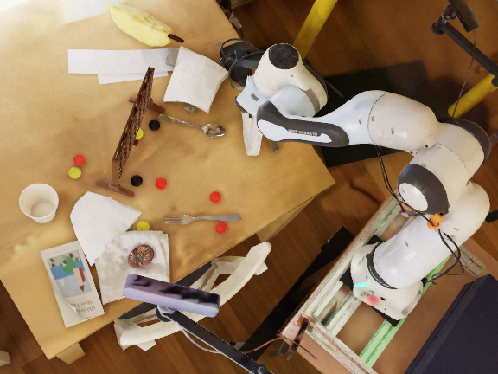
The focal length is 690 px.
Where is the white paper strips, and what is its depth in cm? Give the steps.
Position in the image: (86, 66)
Edges: (68, 61), (165, 60)
Apparent size = √((165 - 68)² + (61 - 60)²) = 97 px
Real size ≈ 26.2 cm
Distance = focal length × real size / apparent size = 690 × 26.2 / 97 = 186.4 cm
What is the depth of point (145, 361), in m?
2.46
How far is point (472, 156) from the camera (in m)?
1.34
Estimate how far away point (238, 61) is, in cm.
167.3
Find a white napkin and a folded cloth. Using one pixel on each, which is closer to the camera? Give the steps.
White napkin: pixel (191, 74), depth ≈ 194.7 cm
Folded cloth: pixel (110, 287), depth ≈ 175.5 cm
Depths: 175.5 < 194.7
Closer: folded cloth
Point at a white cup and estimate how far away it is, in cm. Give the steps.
Position in the image: (42, 210)
Edges: (31, 217), (47, 185)
Apparent size = √((47 - 31)² + (217 - 185)²) = 36 px
Real size ≈ 9.0 cm
Distance = focal length × real size / apparent size = 690 × 9.0 / 36 = 172.5 cm
